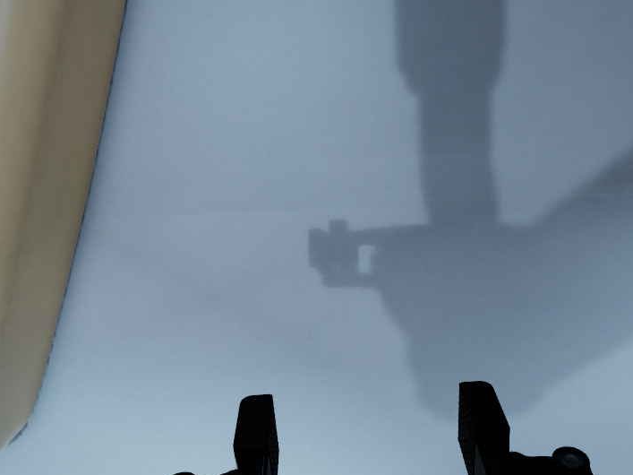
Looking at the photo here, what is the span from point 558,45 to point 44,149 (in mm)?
248

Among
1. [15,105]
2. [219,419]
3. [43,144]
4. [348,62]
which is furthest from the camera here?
[219,419]

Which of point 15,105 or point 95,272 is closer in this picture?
point 15,105

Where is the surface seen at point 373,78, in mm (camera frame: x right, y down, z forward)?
(29, -81, 329)

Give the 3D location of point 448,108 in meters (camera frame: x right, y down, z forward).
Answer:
(0.068, -0.066, 0.333)

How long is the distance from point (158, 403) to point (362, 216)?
16.7cm

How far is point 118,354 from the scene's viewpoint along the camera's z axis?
0.379 metres

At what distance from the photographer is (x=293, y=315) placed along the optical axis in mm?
371

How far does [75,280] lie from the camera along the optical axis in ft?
1.198

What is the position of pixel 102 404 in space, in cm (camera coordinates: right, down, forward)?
(-12.7, 9.9, 39.0)

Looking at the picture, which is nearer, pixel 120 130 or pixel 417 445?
pixel 120 130

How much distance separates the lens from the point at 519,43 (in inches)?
12.71

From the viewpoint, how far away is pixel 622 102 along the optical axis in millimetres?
331

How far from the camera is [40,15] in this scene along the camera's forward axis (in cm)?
25.0

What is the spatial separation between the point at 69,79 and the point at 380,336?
0.691 feet

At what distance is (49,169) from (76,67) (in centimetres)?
4.6

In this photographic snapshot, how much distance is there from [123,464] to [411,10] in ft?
1.025

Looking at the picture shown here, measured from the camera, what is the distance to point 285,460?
402 mm

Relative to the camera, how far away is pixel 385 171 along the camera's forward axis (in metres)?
0.344

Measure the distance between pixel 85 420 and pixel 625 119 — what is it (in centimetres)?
35.0

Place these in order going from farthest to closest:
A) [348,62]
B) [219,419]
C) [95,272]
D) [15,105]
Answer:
[219,419] > [95,272] > [348,62] > [15,105]

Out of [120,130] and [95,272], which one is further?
[95,272]

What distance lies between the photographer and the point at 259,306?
36.9 cm
